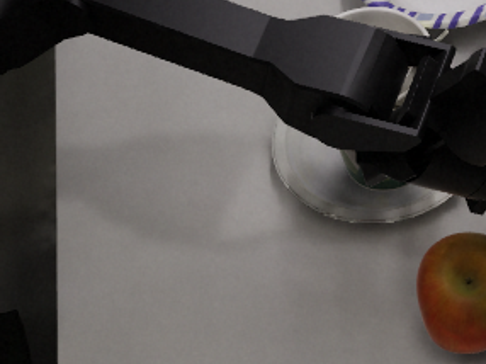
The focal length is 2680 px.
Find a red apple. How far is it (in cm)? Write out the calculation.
Position in the image: (474, 276)
Edges: (473, 231), (473, 353)
Size in pixels = 353 − 231 = 122 px
Actual size ≈ 8.1 cm
Distance = focal length × actual size ÷ size in pixels = 2680 × 8.1 ÷ 122 = 177.9 cm
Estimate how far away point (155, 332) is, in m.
1.826
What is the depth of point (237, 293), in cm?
184.2
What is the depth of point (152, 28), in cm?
168.4
